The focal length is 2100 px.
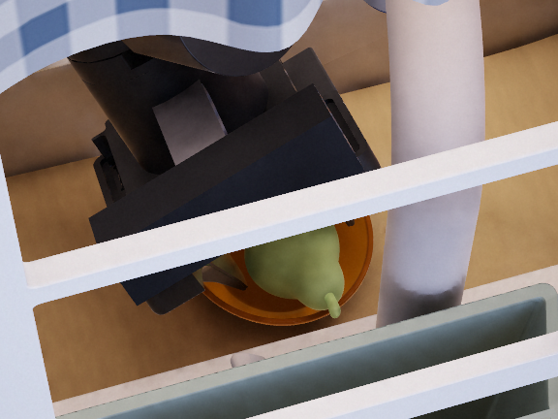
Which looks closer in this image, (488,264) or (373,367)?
(373,367)

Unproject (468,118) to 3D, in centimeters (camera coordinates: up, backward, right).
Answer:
(2.4, -56.3, 5.1)

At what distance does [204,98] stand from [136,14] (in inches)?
16.37

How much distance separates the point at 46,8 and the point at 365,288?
0.595 m

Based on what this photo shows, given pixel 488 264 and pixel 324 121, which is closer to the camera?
pixel 324 121

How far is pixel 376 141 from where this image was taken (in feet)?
3.053

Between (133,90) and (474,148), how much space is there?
1.126ft

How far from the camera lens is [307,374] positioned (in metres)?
0.613

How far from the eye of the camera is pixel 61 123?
89.3cm

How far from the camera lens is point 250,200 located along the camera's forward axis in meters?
0.703

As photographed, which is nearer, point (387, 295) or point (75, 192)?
point (387, 295)

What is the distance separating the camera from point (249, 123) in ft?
2.348

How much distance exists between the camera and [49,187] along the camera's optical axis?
916 mm

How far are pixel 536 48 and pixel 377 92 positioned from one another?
0.249ft

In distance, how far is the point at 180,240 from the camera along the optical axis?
41.3 centimetres

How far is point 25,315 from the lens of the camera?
41.8 cm

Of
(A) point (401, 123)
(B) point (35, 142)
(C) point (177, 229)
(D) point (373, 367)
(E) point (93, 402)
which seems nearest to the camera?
(C) point (177, 229)

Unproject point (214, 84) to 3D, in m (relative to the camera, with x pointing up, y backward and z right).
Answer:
(0.045, -0.761, -0.023)

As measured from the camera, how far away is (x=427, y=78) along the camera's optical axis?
56.0cm

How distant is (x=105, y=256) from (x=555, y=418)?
0.221 m

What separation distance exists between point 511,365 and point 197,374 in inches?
10.48

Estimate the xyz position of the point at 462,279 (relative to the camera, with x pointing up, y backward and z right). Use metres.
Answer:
(-0.021, -0.624, 0.055)

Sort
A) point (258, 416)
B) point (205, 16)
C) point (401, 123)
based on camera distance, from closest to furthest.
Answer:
point (205, 16) → point (258, 416) → point (401, 123)
